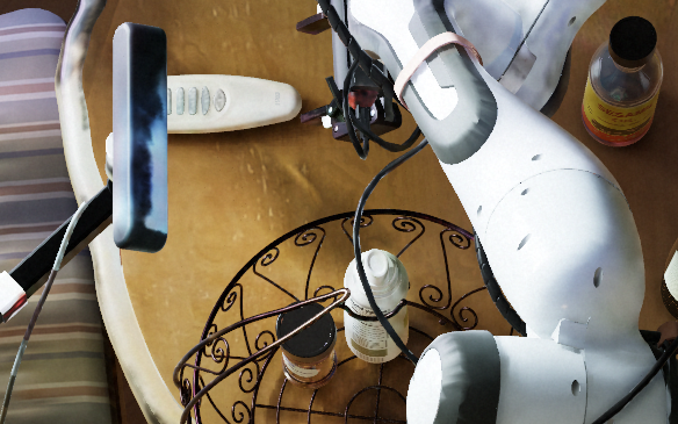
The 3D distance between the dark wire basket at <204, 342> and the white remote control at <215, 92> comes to 0.38 meters.
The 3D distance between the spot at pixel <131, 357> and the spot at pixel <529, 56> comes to 0.51 meters.
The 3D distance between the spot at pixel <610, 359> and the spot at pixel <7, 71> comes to 1.12 meters.
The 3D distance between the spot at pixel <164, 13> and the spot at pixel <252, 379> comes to 0.34 meters.
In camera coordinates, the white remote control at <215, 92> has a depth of 3.65 meters.
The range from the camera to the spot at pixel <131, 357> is 3.61 meters.
